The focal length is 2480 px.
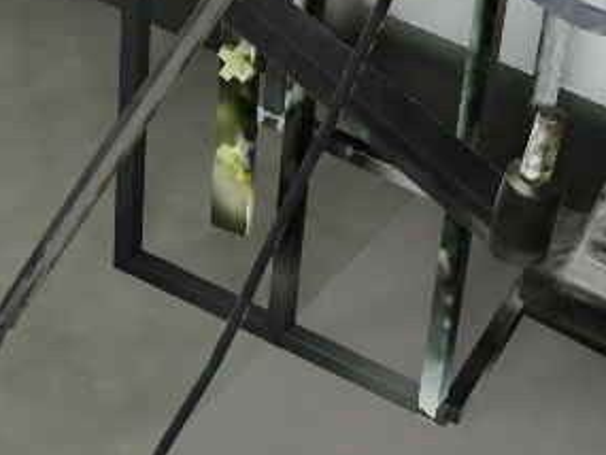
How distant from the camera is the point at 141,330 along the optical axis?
8.300 ft

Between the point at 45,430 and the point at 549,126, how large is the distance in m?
1.654

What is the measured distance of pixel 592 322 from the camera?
8.314 ft

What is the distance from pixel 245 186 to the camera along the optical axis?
232.7 centimetres

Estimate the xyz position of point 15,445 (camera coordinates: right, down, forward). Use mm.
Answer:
(-276, 209, 2393)

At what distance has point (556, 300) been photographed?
8.354 feet

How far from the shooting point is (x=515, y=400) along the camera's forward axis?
249.0 centimetres

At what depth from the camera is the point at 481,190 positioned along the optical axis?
0.845m

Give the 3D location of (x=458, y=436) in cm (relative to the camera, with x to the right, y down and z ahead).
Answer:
(15.3, 20.6, 244.5)

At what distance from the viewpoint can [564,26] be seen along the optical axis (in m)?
2.504

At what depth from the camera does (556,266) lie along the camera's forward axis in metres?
2.522

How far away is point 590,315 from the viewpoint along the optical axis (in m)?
2.531

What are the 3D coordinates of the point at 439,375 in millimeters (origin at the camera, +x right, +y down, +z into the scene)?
(133, 144, 2416)
